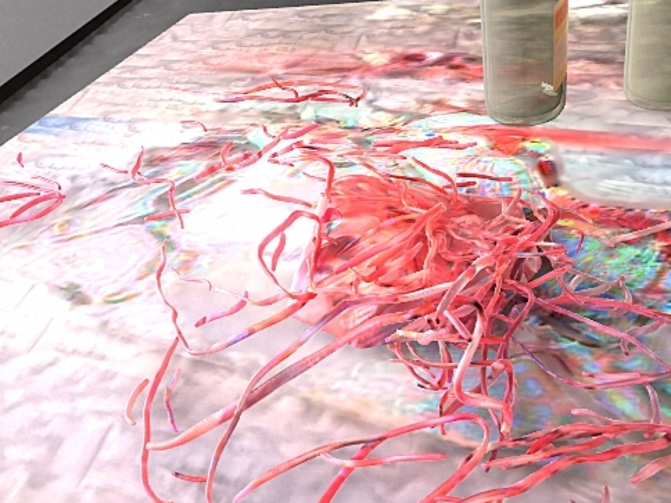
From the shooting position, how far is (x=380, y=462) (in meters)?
0.404

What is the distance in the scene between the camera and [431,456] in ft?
1.311

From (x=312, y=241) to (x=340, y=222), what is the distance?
27mm

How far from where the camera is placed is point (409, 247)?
53.0 cm

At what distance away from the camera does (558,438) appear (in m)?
0.384

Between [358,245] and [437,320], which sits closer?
[437,320]

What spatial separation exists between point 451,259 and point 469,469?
154 mm

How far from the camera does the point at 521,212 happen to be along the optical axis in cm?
57.5

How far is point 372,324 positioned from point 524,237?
18.1cm

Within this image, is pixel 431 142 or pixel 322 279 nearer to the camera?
pixel 322 279

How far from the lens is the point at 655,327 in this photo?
0.465 metres

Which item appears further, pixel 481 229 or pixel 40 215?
pixel 40 215

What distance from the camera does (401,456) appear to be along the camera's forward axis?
403mm

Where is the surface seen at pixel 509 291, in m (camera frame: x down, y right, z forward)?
(0.027, 0.115, 0.506)

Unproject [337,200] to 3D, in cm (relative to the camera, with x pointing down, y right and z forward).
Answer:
(-3.9, 0.2, 58.5)

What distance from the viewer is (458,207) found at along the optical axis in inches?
22.92

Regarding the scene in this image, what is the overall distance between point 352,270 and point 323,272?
0.175 ft
